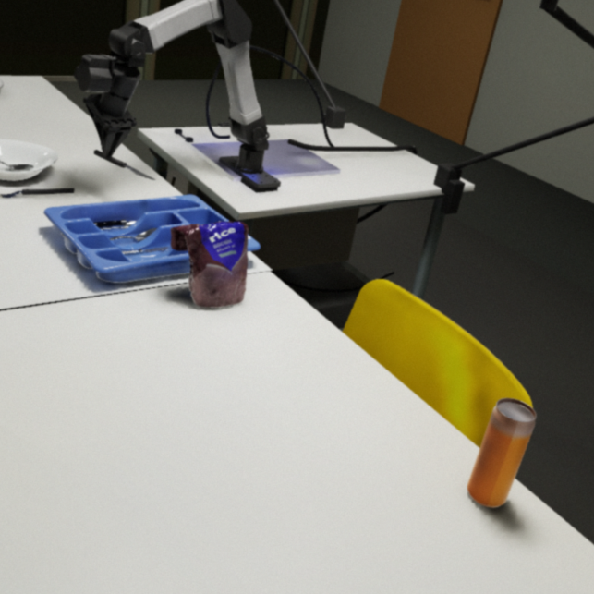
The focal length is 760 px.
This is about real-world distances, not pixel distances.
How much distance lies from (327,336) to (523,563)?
1.699 feet

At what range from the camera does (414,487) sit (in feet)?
3.353

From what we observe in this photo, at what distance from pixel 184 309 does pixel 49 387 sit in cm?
31.5

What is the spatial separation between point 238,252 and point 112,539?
2.007 ft

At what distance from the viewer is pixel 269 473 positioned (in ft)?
3.273

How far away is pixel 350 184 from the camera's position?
2.002 m

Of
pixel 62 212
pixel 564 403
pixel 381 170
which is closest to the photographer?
pixel 62 212

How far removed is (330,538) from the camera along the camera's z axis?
0.916m

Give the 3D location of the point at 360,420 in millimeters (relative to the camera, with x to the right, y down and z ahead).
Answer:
(93, 182, 1132)

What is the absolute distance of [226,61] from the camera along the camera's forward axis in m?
1.715

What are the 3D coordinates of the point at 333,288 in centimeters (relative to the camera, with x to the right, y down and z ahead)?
(10.9, -2.5, 227.9)

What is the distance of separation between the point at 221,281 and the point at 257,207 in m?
0.473

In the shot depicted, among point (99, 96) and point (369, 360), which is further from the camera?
point (99, 96)

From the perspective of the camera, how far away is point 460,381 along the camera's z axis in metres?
1.348

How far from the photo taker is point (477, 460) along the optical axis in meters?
1.007

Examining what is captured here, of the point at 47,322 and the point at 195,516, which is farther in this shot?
the point at 47,322

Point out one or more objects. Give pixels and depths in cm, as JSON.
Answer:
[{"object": "bag", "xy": [229, 242], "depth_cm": 133.6}, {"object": "orange drink can", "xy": [487, 475], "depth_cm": 99.1}, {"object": "blue cutlery tray", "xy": [95, 250], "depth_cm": 136.9}]

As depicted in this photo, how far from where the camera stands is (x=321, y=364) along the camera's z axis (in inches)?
49.21
